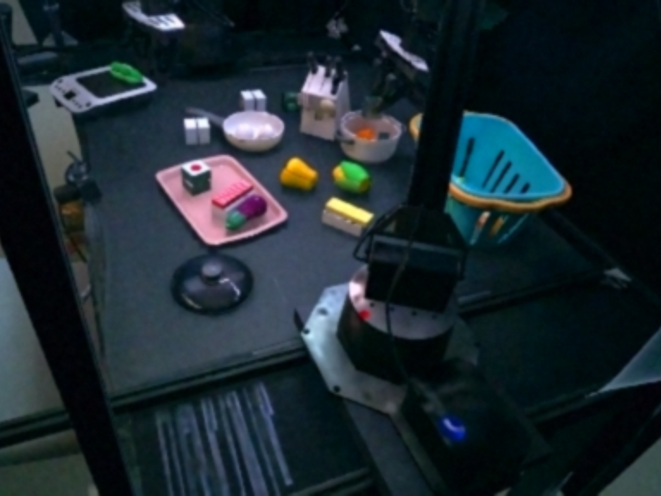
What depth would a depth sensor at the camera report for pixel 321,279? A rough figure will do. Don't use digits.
seventy-six centimetres

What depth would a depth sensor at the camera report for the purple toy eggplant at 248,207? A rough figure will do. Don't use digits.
eighty-two centimetres

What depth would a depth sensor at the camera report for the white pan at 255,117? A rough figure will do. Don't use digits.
one hundred six centimetres

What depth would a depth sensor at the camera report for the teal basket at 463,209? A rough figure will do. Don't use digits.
seventy-nine centimetres

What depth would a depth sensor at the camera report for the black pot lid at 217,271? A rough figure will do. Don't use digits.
seventy-one centimetres

